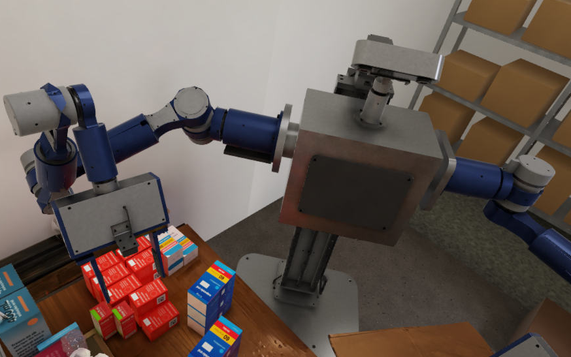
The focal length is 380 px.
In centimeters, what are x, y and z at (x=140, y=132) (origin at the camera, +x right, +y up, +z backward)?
(-28.2, 8.9, -72.1)

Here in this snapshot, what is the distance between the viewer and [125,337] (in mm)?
851

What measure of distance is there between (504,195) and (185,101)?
2.302 feet

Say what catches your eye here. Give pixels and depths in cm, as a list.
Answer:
- tall teal box [27,316]: 69.8 cm

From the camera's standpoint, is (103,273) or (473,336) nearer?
(473,336)

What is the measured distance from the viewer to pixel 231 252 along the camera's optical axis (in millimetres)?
2045

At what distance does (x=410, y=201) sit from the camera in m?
0.800

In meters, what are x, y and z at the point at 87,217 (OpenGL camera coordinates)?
(-0.290, -0.057, -0.541)

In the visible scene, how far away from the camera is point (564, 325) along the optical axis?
1.825m

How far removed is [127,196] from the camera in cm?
57.0

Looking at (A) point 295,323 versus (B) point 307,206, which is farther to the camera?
(A) point 295,323

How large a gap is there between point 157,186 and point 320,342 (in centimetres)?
103.7

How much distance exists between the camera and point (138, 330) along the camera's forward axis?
2.880ft

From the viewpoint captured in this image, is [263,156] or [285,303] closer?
[263,156]

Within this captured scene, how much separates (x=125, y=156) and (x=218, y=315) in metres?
0.442

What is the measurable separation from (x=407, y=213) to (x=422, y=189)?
7.1cm

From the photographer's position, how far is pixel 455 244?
94.44 inches

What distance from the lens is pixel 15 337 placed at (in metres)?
0.697
